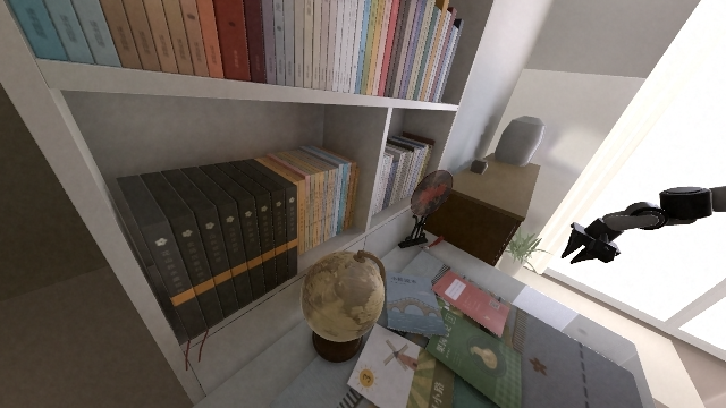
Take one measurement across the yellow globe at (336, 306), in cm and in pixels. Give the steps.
Physical size ≈ 17.6 cm
Endpoints: (300, 306), (383, 306)
Size in pixels = 383 - 300 = 83 px
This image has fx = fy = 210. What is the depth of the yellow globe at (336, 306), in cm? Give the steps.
Depth = focal length · physical size / size in pixels = 210 · 17.6 / 83 = 44.5 cm
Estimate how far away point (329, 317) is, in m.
0.414
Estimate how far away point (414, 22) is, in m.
0.470
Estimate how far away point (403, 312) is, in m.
0.648
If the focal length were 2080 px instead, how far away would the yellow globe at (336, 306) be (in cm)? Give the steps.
Depth = focal length · physical size / size in pixels = 2080 · 17.6 / 83 = 441.1 cm
